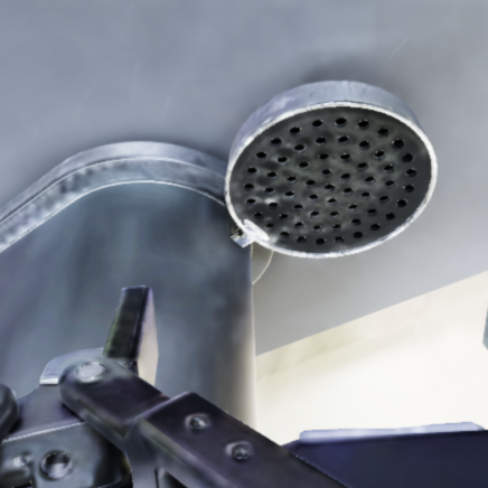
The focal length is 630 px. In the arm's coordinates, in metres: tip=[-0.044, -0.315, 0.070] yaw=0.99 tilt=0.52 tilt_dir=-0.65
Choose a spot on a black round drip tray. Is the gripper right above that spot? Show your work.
Black round drip tray: at (310, 171)
Where the gripper would land: (285, 30)
Gap right in the picture ≈ 0.011 m
Gap up in the picture ≈ -0.043 m
Picture right, in the arm's axes = (cos(yaw), sin(yaw)) = (cos(0.99), sin(0.99)) = (0.549, 0.836)
Picture up, in the arm's axes = (-sin(yaw), cos(yaw)) = (-0.836, 0.549)
Move = gap right × picture right + gap up × picture up = 0.011 × (0.549, 0.836) + (-0.043) × (-0.836, 0.549) = (0.042, -0.014) m
Target = tip + move = (-0.044, -0.315) + (0.042, -0.014) = (-0.002, -0.329) m
Length of the move = √(0.042² + (-0.014)²) = 0.044 m
Lined up (within 0.02 m)? 0.044 ≥ 0.02, so no
